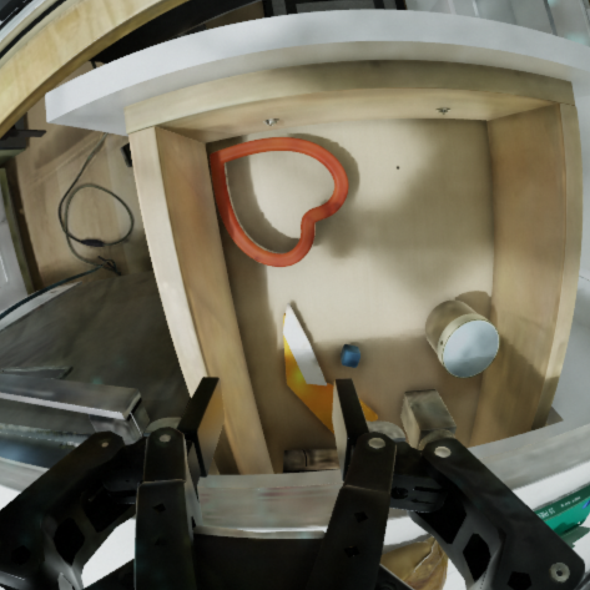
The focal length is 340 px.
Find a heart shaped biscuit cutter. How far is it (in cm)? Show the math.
Position in the image: (282, 261)
Edges: (219, 213), (349, 187)
Apparent size = √((349 - 219)² + (213 - 187)²) = 133 px
Real size ≈ 9.7 cm
Depth = focal length · real size / apparent size = 340 · 9.7 / 133 = 24.8 cm
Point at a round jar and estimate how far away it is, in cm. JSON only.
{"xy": [462, 349], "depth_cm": 25.8}
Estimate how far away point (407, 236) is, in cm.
28.3
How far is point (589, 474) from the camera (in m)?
0.14
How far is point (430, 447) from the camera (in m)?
0.08
